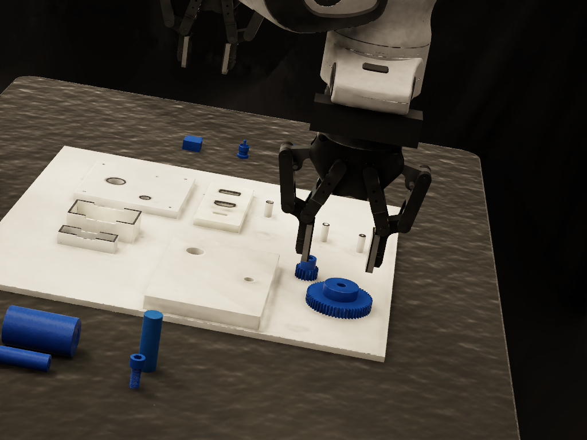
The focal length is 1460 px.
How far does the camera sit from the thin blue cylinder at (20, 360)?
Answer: Roughly 3.8 ft.
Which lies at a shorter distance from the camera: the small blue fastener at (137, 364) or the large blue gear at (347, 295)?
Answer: The small blue fastener.
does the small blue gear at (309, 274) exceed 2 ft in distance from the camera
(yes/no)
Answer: Yes.
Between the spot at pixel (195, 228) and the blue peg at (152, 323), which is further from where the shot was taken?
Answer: The spot at pixel (195, 228).
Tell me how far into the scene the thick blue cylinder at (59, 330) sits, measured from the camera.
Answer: Roughly 3.8 ft.
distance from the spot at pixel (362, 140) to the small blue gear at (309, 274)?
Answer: Roughly 0.6 ft.
